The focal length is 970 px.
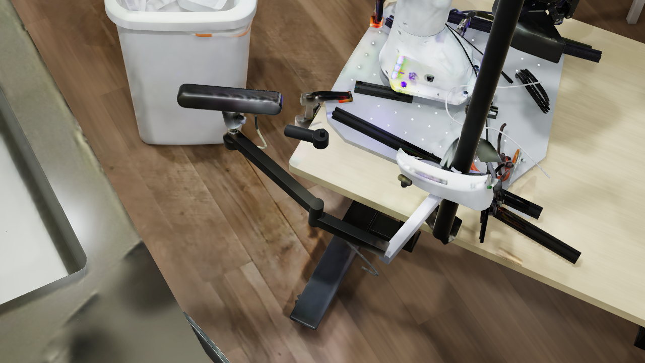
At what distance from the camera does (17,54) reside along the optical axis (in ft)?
6.197

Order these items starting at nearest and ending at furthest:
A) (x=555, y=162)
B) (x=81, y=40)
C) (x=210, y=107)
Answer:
(x=210, y=107)
(x=555, y=162)
(x=81, y=40)

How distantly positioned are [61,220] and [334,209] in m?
1.149

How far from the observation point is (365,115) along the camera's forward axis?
2102mm

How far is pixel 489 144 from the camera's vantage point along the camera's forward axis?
1.769 m

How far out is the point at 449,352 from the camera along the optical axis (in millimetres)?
2622

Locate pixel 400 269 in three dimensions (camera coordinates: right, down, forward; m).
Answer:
(0.220, 0.250, 2.751)

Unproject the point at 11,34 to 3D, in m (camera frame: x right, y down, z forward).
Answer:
(-0.612, -0.289, 1.916)

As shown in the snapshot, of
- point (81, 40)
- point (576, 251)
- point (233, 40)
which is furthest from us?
point (81, 40)

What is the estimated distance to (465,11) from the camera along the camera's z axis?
2.211 metres

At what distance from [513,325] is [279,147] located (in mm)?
871

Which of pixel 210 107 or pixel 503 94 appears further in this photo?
pixel 503 94

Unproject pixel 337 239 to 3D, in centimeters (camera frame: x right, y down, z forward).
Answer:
(4.1, 15.9, 268.6)

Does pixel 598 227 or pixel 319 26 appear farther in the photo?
pixel 319 26

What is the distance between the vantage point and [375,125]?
82.22 inches

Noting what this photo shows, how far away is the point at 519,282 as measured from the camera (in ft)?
9.058

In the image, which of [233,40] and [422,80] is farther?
[233,40]

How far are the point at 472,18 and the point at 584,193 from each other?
502mm

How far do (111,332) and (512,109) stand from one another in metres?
1.024

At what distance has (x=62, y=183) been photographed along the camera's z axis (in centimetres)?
173.4

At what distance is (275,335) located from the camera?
102.67 inches

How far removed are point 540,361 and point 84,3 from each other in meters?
1.842

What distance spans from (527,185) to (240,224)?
3.310 feet
